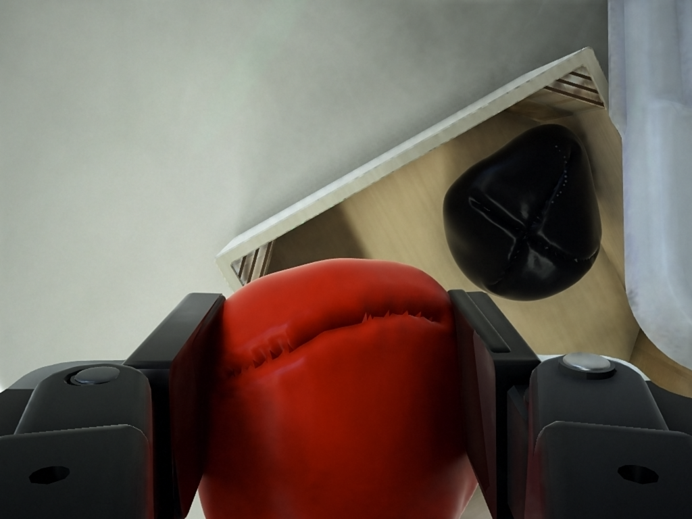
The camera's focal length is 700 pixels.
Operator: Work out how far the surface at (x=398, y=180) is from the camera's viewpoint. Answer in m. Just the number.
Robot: 0.273
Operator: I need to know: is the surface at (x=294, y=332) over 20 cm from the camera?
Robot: No
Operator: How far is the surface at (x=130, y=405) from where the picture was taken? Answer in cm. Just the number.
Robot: 6.7
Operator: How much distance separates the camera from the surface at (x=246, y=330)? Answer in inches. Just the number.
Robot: 4.0
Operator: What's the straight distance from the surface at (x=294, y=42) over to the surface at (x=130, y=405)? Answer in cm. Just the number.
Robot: 22.3
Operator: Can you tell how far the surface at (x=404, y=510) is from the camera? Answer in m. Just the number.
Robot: 0.092
